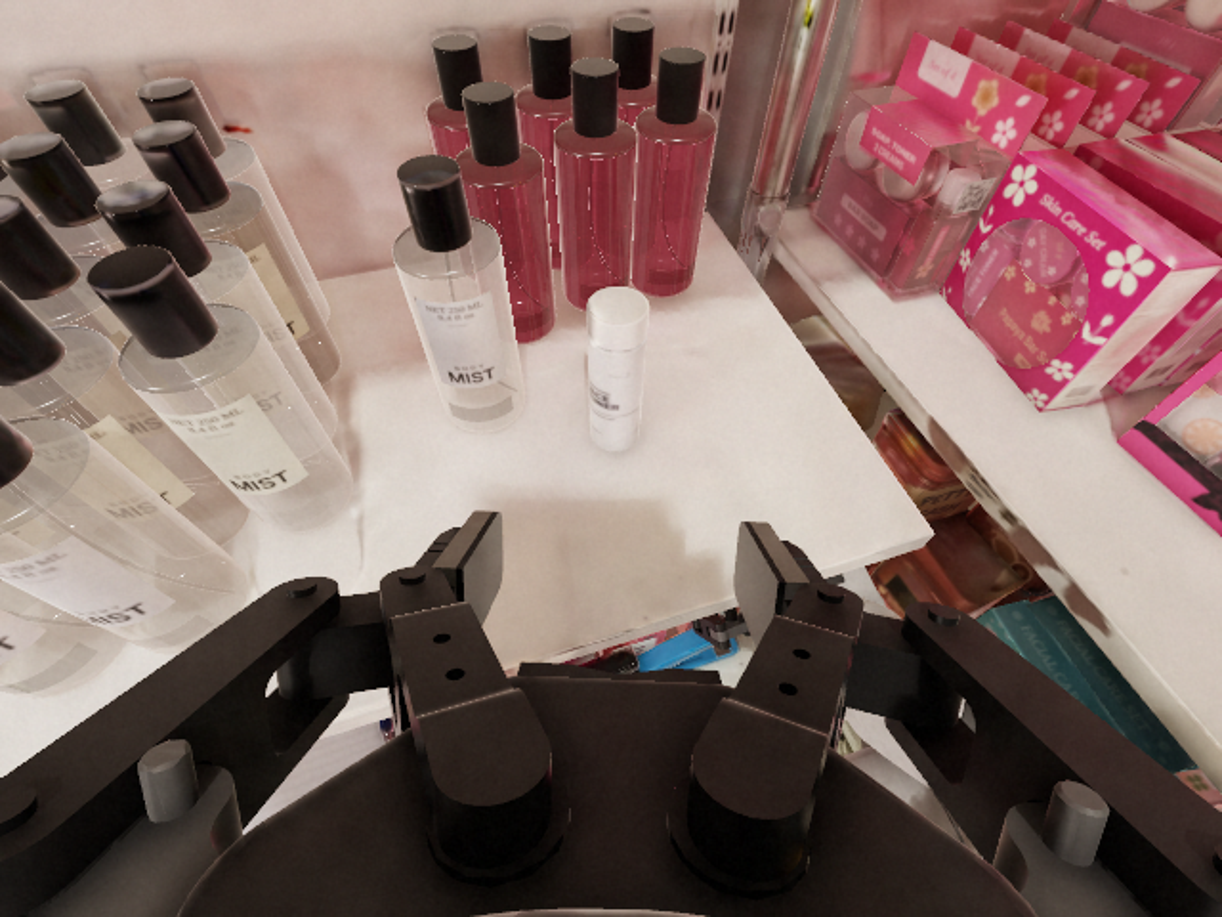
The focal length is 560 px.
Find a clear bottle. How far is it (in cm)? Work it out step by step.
Pixel: (474, 331)
Edge pixels: (418, 334), (513, 318)
Span in pixels = sqrt((513 - 418)**2 + (334 - 318)**2) = 96 px
Physical span ~ 5.2 cm
Distance from the camera = focal length * physical span / span in pixels = 560 * 5.2 / 96 = 30.3 cm
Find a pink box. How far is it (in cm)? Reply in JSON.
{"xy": [1188, 161], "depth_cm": 37.5}
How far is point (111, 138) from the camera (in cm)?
31.7
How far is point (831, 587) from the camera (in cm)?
10.8
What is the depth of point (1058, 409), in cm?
39.3
